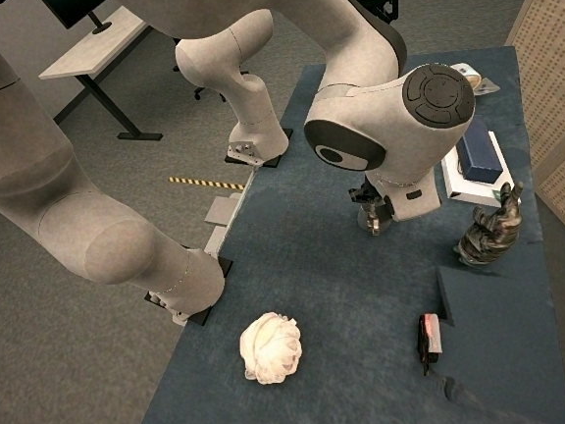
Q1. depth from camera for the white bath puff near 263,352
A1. The z-distance from the camera to the white bath puff near 263,352 is 44.9 cm.

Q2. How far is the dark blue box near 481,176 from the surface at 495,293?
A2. The surface at 495,293 lies at a distance from the dark blue box near 481,176 of about 26.2 cm.

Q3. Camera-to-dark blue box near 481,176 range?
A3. The scene depth at the dark blue box near 481,176 is 57.4 cm.

